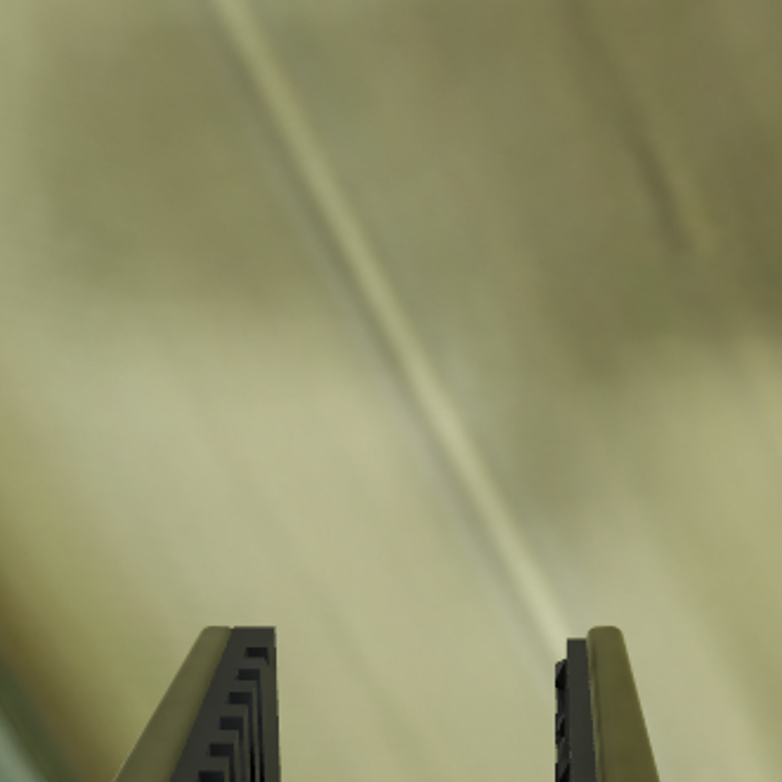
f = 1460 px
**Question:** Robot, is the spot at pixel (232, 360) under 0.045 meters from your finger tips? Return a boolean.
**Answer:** False

